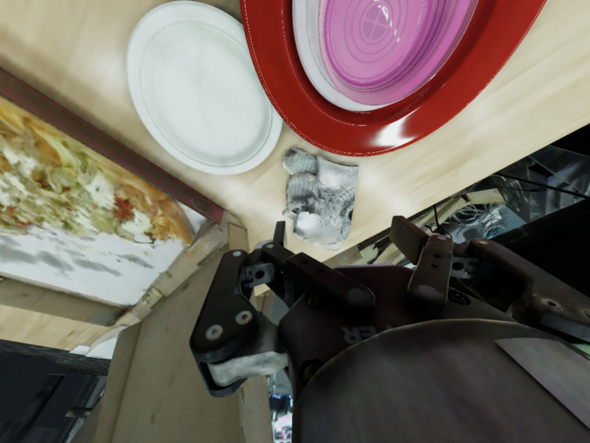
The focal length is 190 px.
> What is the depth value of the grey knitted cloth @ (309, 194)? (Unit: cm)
29.7 cm
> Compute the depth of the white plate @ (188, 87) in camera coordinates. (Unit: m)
0.203 m
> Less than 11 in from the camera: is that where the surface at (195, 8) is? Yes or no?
yes
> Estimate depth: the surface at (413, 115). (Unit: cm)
22.7 cm
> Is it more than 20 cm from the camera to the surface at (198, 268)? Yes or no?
yes
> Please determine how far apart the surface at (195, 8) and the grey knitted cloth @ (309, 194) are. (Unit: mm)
218 mm
